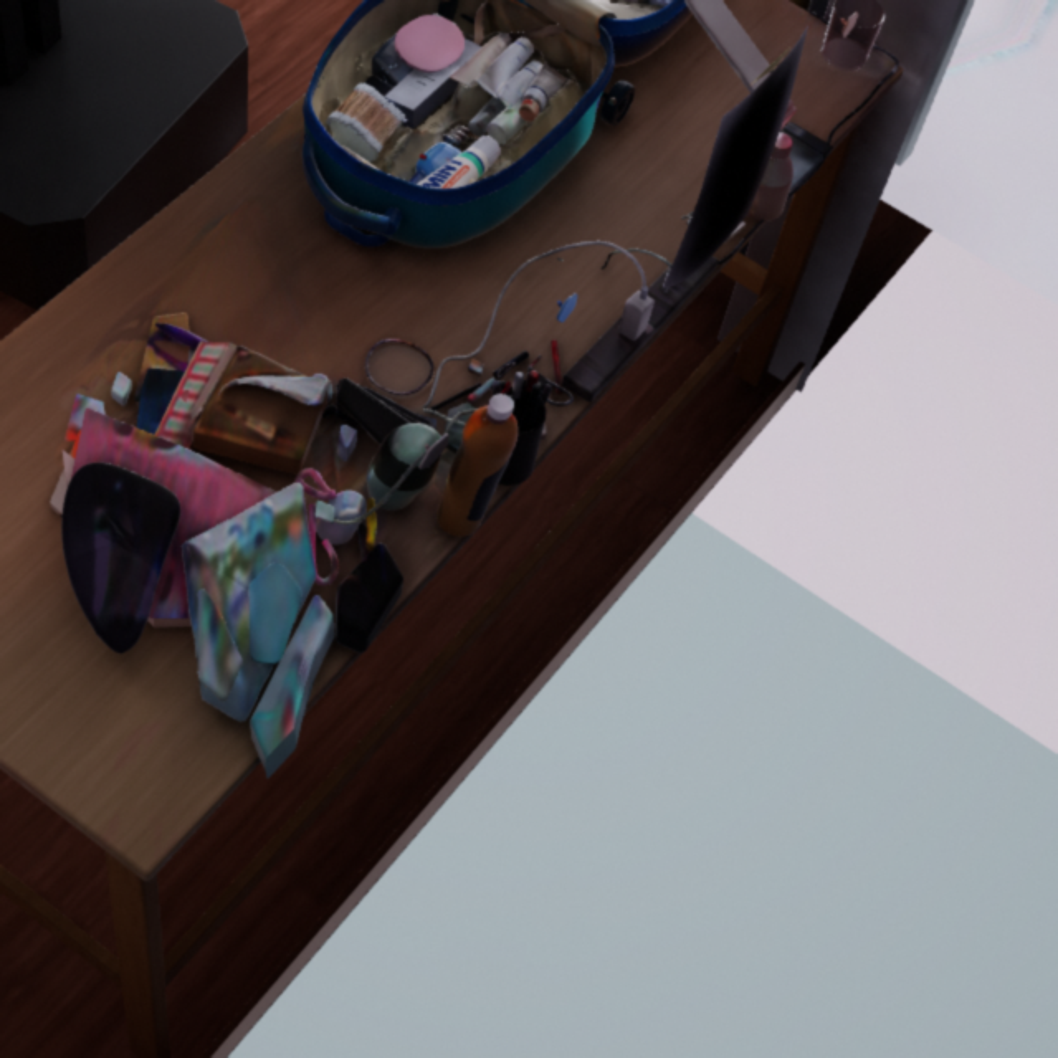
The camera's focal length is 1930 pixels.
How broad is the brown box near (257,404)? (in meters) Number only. 0.13
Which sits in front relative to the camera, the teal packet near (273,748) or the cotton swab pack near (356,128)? teal packet
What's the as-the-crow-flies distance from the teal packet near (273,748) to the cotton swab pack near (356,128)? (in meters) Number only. 0.87
